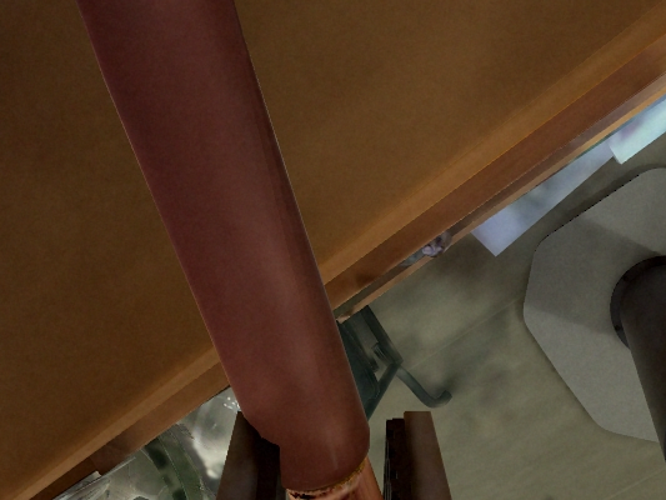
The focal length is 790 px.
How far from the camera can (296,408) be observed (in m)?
0.125

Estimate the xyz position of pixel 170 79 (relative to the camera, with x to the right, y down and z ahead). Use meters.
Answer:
(-0.024, -0.025, 0.118)

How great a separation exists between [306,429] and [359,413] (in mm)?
10

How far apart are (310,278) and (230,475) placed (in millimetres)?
32

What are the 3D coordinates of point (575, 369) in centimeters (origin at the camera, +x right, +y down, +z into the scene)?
(49.2, 24.2, 161.0)

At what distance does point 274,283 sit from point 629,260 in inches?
61.01

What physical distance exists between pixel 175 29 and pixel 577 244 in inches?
60.93

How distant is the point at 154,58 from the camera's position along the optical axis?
0.386 feet

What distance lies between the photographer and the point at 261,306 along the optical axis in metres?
0.122

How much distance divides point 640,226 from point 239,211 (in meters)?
1.548

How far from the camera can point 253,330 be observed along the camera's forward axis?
0.123m

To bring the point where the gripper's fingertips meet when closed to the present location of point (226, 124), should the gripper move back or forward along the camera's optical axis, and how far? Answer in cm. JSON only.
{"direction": "back", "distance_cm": 1.9}

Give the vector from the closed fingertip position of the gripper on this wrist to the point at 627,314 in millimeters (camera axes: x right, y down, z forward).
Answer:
(520, 76, 1261)

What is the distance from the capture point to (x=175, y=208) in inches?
4.81

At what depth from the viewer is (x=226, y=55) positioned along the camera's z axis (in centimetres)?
11.6

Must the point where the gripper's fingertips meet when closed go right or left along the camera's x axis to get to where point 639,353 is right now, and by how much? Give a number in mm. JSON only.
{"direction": "right", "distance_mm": 451}

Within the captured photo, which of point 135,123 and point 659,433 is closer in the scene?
point 135,123

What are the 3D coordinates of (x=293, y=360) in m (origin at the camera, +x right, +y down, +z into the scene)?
(-0.006, 0.017, 0.123)

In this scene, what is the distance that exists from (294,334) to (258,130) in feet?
0.104

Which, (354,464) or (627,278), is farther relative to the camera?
(627,278)

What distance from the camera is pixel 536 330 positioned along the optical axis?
5.320 feet

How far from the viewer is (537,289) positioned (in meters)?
1.610

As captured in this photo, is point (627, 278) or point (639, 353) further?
point (627, 278)

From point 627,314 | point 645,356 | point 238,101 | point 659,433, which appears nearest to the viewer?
point 238,101

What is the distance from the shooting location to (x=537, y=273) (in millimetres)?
1606

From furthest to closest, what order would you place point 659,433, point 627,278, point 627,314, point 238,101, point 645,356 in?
point 627,278 → point 627,314 → point 645,356 → point 659,433 → point 238,101

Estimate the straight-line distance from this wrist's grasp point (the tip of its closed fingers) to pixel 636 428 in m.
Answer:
1.609
